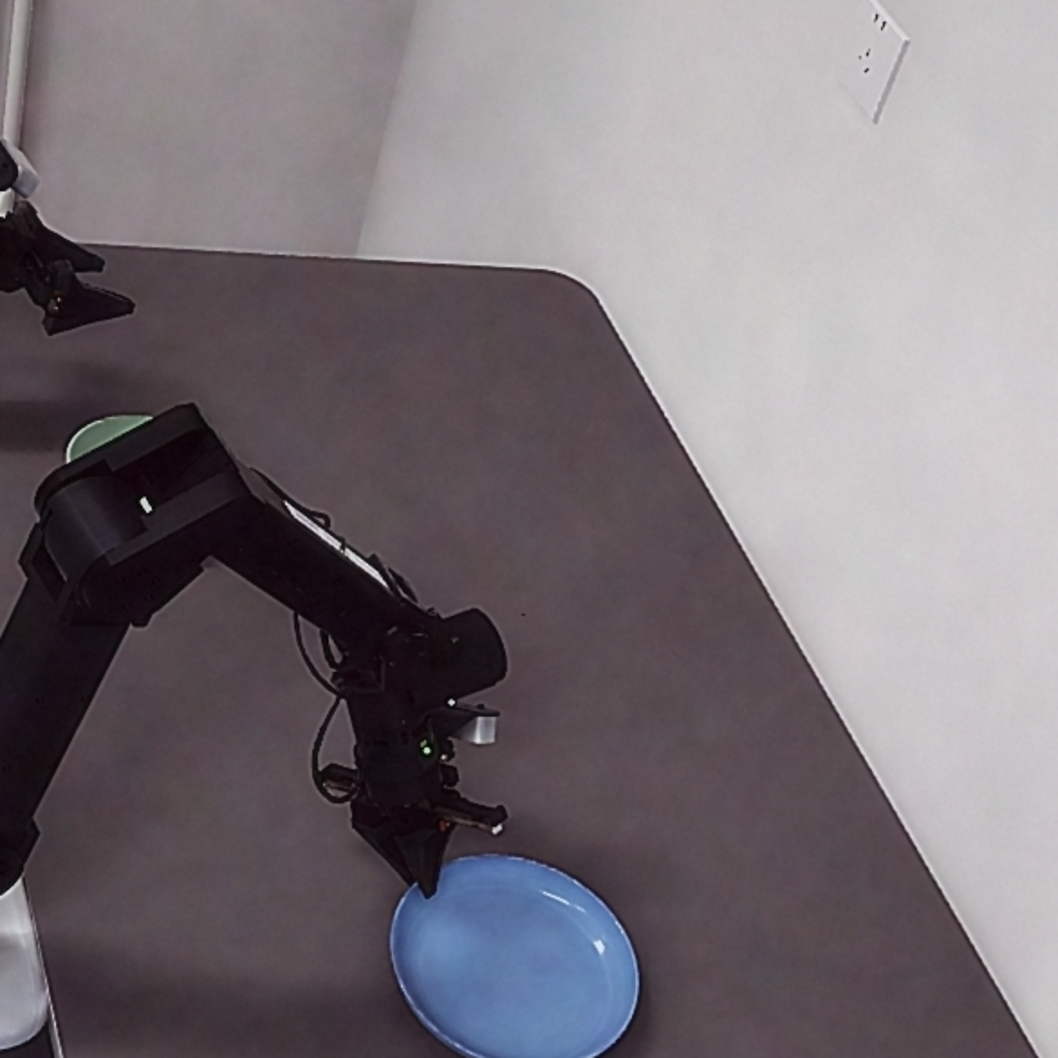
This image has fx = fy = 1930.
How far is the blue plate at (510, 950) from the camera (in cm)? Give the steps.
Actual span ≈ 19.7 cm
Opposite edges: (397, 906), (627, 1021)
Span in pixels = √((627 − 397)² + (1021 − 906)²) = 257 px
Distance = focal length × actual span ÷ span in pixels = 1930 × 19.7 ÷ 257 = 147.9 cm
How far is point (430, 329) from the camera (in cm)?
206.7
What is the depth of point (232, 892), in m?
1.48
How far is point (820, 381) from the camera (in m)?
1.81
